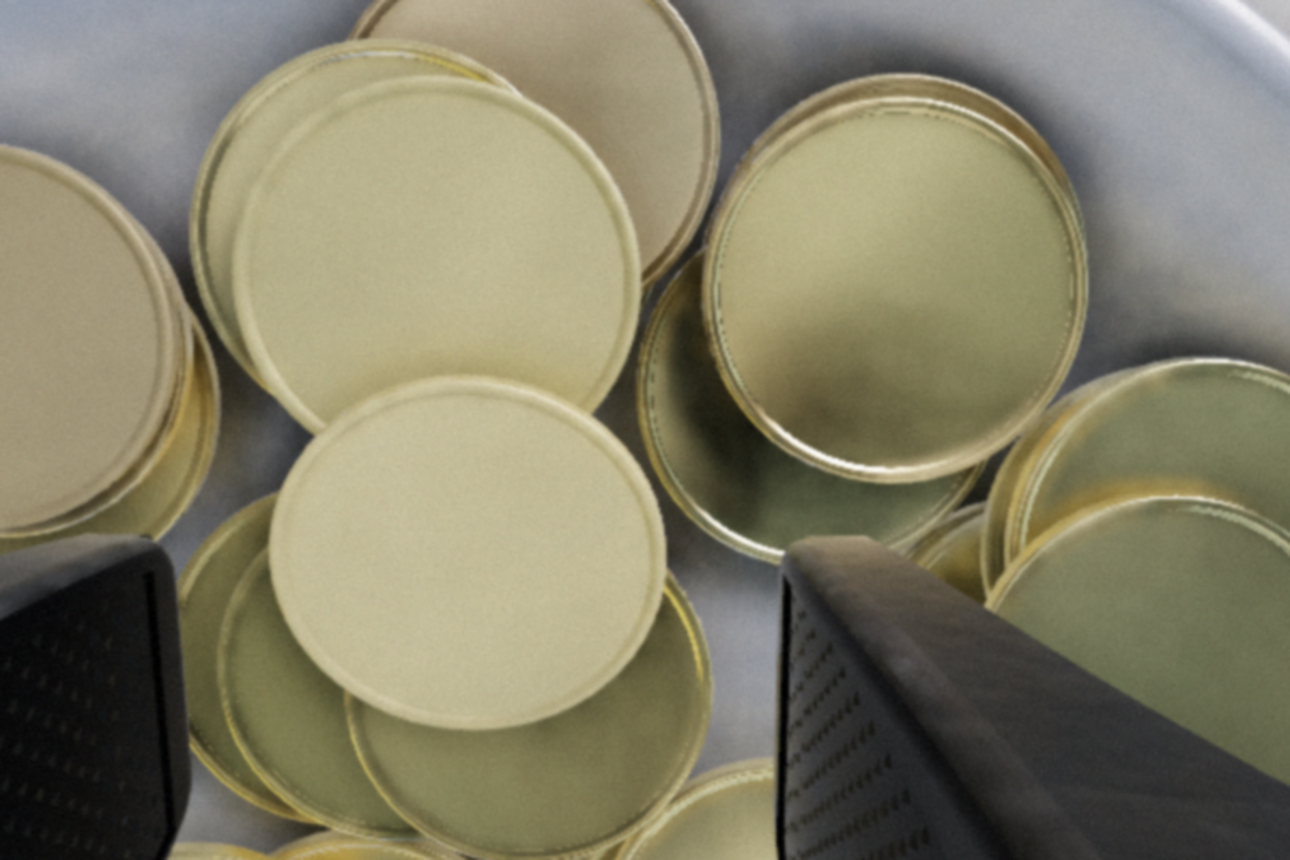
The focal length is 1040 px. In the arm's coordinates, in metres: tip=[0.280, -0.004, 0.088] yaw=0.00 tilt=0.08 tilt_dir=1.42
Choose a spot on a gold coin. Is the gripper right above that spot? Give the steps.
Gold coin: pixel (456, 553)
Going straight down, the gripper lands at: (509, 564)
Offset right in the picture ≈ -0.004 m
Offset up in the picture ≈ 0.002 m
Picture right, in the arm's axes = (cos(yaw), sin(yaw)) = (cos(0.00), sin(0.00)) = (1.000, 0.000)
Picture up, in the arm's axes = (-sin(yaw), cos(yaw)) = (0.000, 1.000)
Move = offset right × picture right + offset up × picture up = -0.004 × (1.000, 0.000) + 0.002 × (0.000, 1.000) = (-0.004, 0.002) m
New position = tip + move = (0.280, -0.004) + (-0.004, 0.002) = (0.276, -0.002) m
Length of the move = √((-0.004)² + 0.002²) = 0.004 m
Lined up (within 0.02 m)? 0.004 < 0.02, so yes
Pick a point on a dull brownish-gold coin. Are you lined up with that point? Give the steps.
Dull brownish-gold coin: pixel (29, 330)
Going straight down, the gripper lands at: (509, 564)
Offset right in the picture ≈ -0.042 m
Offset up in the picture ≈ 0.020 m
Picture right, in the arm's axes = (cos(yaw), sin(yaw)) = (cos(0.00), sin(0.00)) = (1.000, 0.000)
Picture up, in the arm's axes = (-sin(yaw), cos(yaw)) = (0.000, 1.000)
Move = offset right × picture right + offset up × picture up = -0.042 × (1.000, 0.000) + 0.020 × (0.000, 1.000) = (-0.042, 0.020) m
New position = tip + move = (0.280, -0.004) + (-0.042, 0.020) = (0.238, 0.016) m
Length of the move = √((-0.042)² + 0.020²) = 0.047 m
Lined up (within 0.02 m)? 0.047 ≥ 0.02, so no
